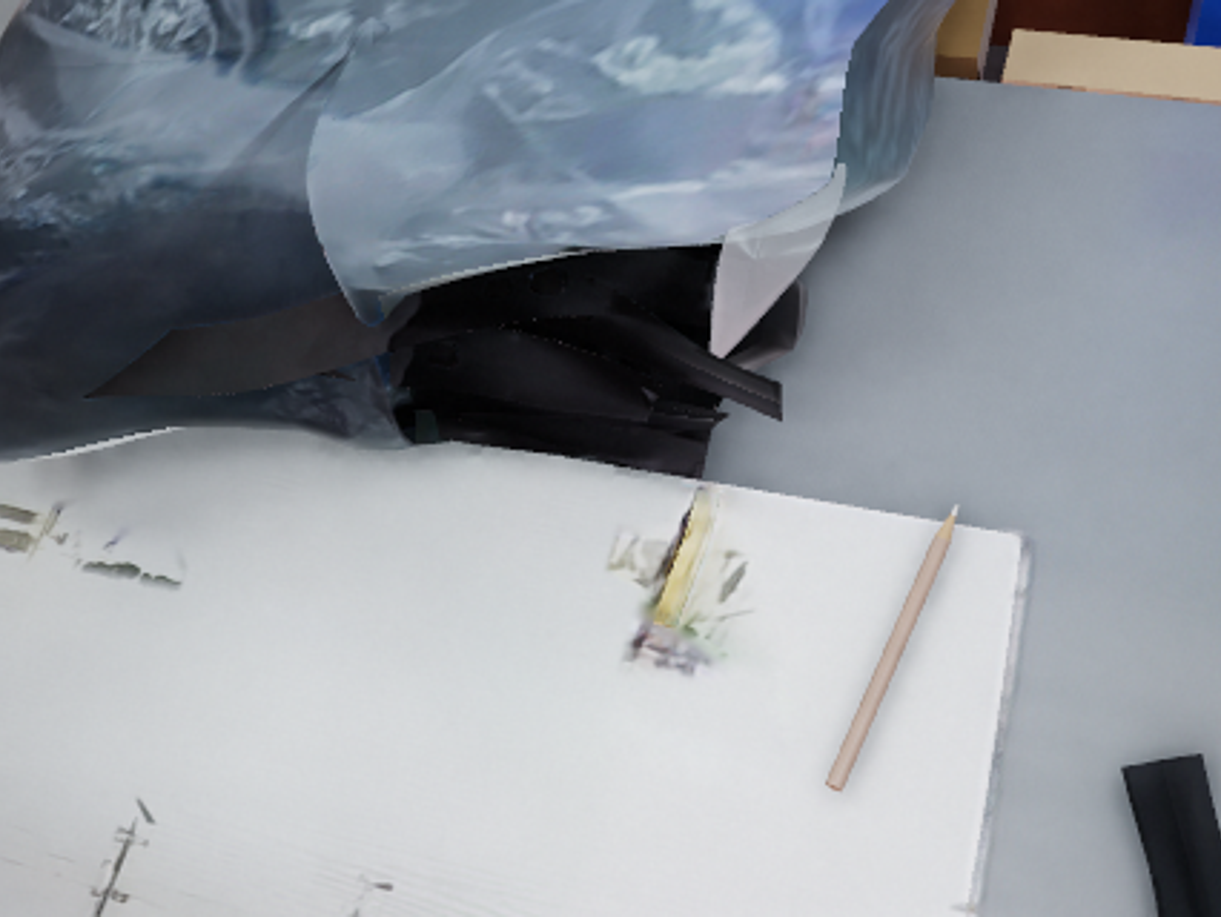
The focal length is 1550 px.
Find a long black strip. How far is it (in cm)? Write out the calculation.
Pixel: (1199, 843)
Edge pixels: (1143, 851), (1220, 831)
Apparent size = √((1220 - 1143)² + (851 - 831)²) = 80 px
Actual size ≈ 3.2 cm
Distance from the camera = focal length × actual size / apparent size = 1550 × 3.2 / 80 = 62.0 cm
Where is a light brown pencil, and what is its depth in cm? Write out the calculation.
Pixel: (921, 583)
Edge pixels: (832, 790), (957, 506)
Apparent size = √((957 - 832)² + (790 - 506)²) = 310 px
Actual size ≈ 13.6 cm
Distance from the camera = focal length × actual size / apparent size = 1550 × 13.6 / 310 = 68.0 cm
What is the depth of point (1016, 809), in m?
0.617
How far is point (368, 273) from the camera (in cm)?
64.7
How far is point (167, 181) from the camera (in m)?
0.660
